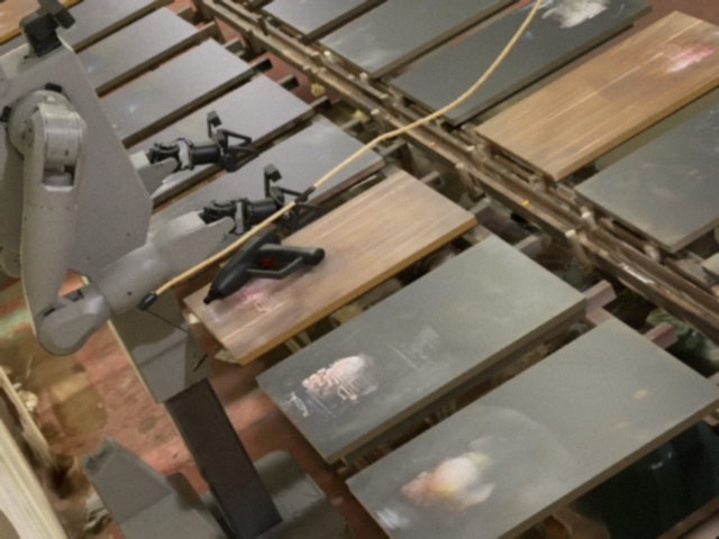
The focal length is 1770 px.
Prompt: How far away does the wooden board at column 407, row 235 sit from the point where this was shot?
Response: Around 4.04 m

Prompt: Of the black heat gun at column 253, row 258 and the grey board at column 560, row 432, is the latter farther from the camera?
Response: No

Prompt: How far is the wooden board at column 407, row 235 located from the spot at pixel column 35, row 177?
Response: Around 0.86 m

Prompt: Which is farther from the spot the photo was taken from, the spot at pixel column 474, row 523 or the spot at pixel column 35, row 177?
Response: The spot at pixel column 35, row 177

